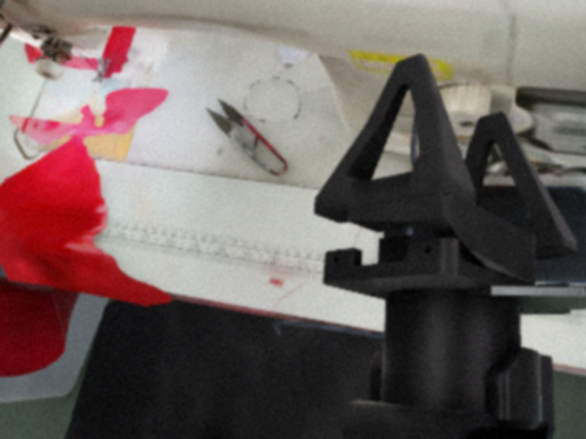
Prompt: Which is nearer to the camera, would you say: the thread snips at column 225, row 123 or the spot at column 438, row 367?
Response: spot at column 438, row 367

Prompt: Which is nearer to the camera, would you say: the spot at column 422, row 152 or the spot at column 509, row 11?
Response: spot at column 422, row 152

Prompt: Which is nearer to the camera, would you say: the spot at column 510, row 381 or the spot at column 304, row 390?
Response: spot at column 510, row 381

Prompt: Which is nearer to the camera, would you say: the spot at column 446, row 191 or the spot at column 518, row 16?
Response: spot at column 446, row 191

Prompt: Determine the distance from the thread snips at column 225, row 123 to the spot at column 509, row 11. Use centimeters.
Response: 31.6

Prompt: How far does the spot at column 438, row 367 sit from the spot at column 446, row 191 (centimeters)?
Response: 6.9

